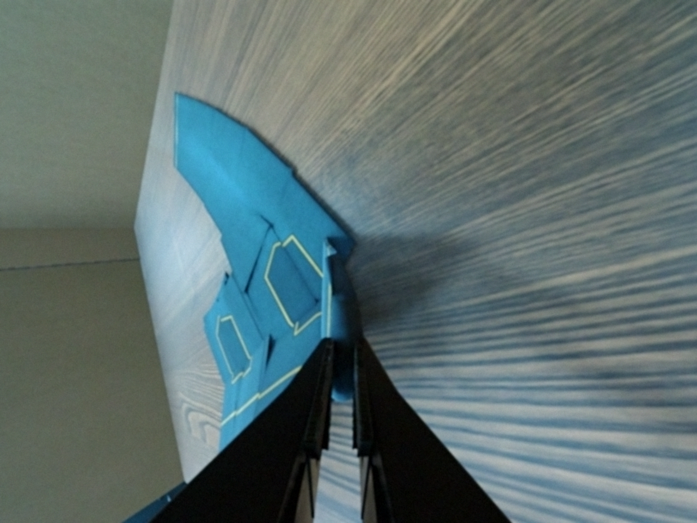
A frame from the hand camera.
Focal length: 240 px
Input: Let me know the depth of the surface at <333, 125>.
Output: 16.6 centimeters.
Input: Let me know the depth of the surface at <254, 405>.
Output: 19.3 centimeters.
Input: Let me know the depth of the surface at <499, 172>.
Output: 10.5 centimeters.
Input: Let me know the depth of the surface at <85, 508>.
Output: 56.7 centimeters.
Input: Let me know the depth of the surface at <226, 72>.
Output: 26.1 centimeters.
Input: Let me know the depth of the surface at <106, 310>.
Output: 70.5 centimeters.
